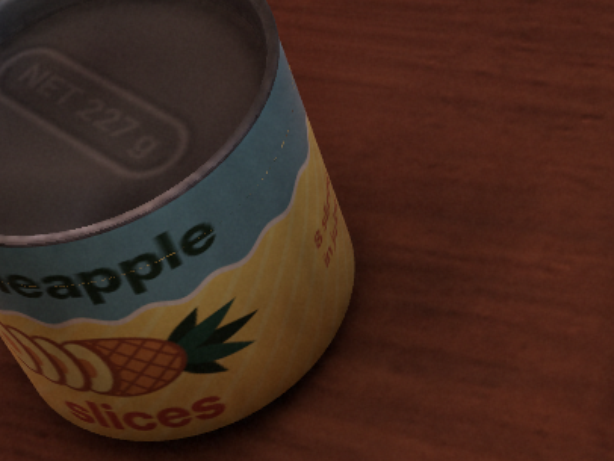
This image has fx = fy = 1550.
Where along the depth axis is pixel column 188, row 35, counting from the camera? In cm, please.
26.0 centimetres.

Could you estimate how far pixel column 554, row 148 is from the camera? In cm, please.
29.0 centimetres.

Can you tell me which is farther away, pixel column 80, row 312 or pixel column 564, row 23?
Pixel column 564, row 23.

Measure pixel column 599, row 241 to pixel column 248, row 363, straight line. In cm, please.
6.6 centimetres.

Can you tell how far pixel column 578, row 118 is from the camera? In cm, please.
29.3 centimetres.

What's the distance from my viewpoint to pixel column 599, row 241? In cm, please.
27.3 centimetres.

